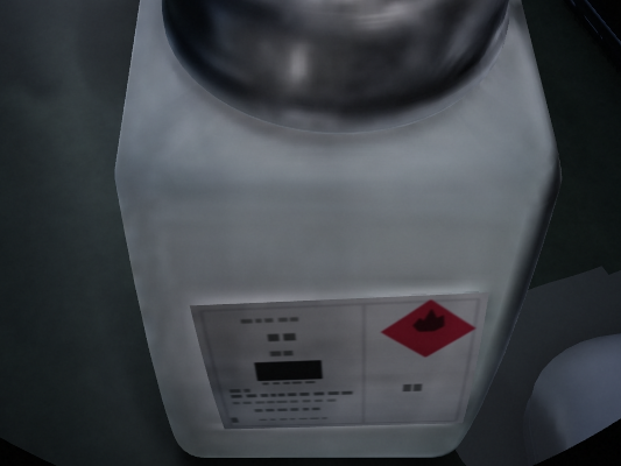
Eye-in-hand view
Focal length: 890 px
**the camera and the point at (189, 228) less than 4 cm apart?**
no

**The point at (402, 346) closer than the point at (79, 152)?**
yes

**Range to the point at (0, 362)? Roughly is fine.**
17 cm

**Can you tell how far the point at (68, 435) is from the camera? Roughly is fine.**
17 cm

